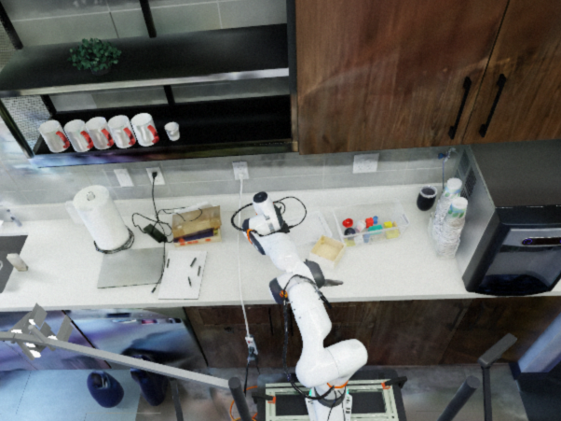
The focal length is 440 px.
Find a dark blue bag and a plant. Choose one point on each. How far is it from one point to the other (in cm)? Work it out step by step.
Dark blue bag: pixel (109, 392), depth ~ 250.8 cm
Plant: pixel (94, 63), depth ~ 146.3 cm
Difference in the image plane ~ 140.7 cm
Depth difference = 250.8 - 146.3 = 104.5 cm
Distance = sqrt(difference in the image plane**2 + depth difference**2) = sqrt(140.7**2 + 104.5**2) = 175.3 cm
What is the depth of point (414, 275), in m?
2.034
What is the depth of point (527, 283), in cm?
191.0
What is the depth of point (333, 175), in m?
2.207
